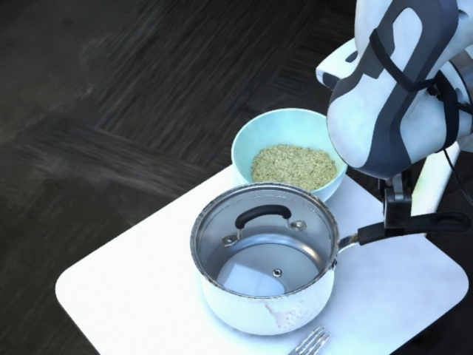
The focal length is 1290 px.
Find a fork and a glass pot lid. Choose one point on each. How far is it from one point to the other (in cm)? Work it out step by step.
Fork: pixel (297, 347), depth ≈ 152.4 cm
Glass pot lid: pixel (245, 248), depth ≈ 149.3 cm
Difference in the image plane ≈ 13.4 cm
Depth difference = 152.4 - 149.3 = 3.1 cm
Total distance = √(difference in the image plane² + depth difference²) = √(13.4² + 3.1²) = 13.8 cm
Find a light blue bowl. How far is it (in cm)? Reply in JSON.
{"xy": [281, 132], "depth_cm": 170.2}
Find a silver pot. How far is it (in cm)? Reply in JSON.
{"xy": [264, 322], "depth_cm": 150.5}
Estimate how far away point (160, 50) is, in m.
2.810
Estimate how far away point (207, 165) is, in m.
2.577
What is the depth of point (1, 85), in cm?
277.4
